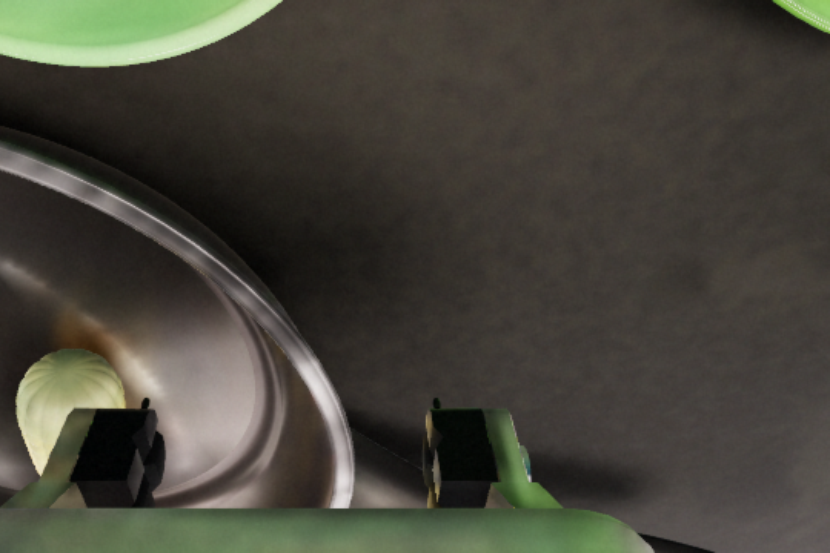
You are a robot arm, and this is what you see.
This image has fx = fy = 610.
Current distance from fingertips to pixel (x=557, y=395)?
14.0 cm
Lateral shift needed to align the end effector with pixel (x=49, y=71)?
left: 6.4 cm
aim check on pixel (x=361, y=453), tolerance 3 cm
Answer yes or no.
no
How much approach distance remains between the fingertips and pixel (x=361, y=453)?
5.3 cm
